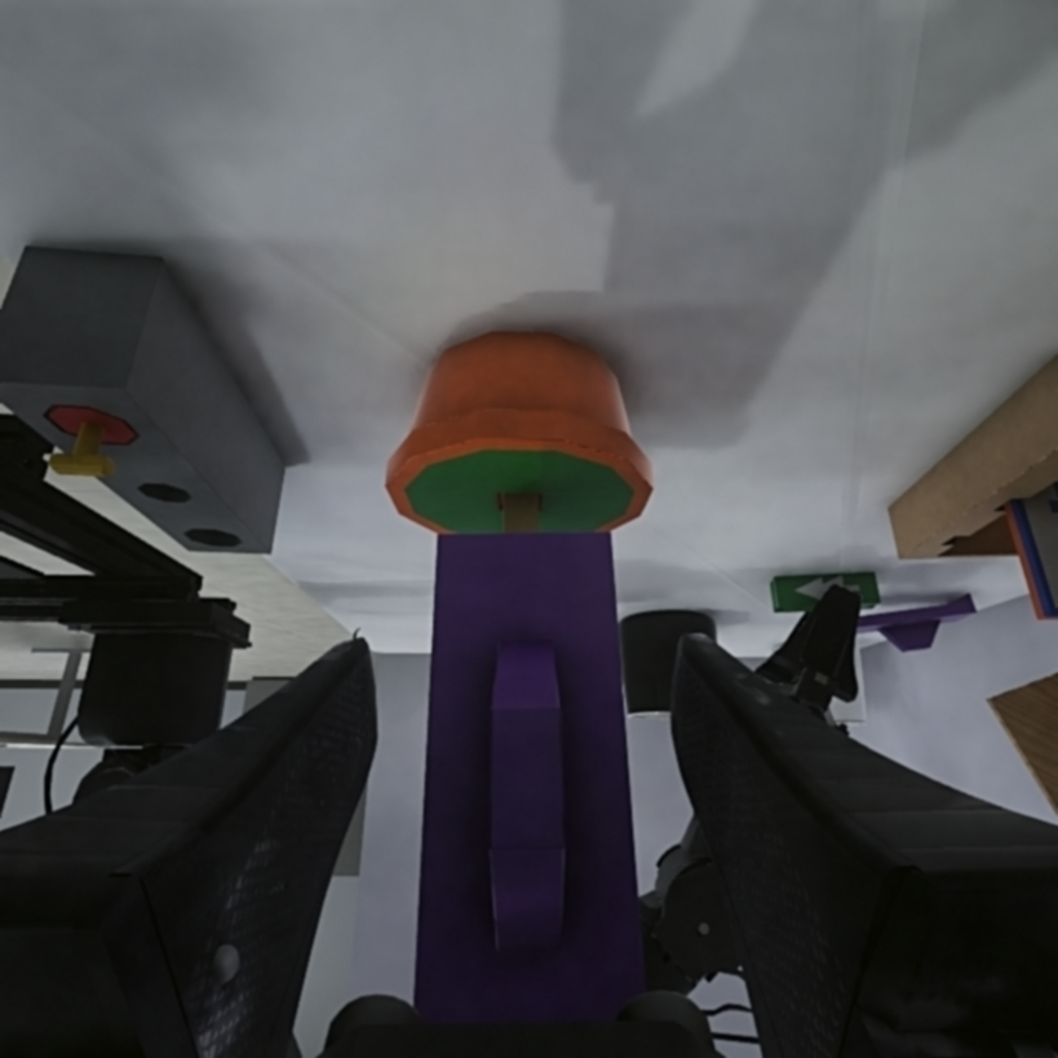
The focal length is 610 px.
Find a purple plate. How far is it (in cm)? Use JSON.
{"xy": [558, 875], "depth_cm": 8.4}
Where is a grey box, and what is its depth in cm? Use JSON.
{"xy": [182, 423], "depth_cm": 18.8}
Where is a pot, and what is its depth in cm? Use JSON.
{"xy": [489, 436], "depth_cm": 17.5}
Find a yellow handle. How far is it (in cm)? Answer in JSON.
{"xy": [88, 462], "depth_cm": 16.6}
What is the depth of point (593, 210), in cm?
15.7
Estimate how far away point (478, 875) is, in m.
0.099
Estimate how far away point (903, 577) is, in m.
0.462
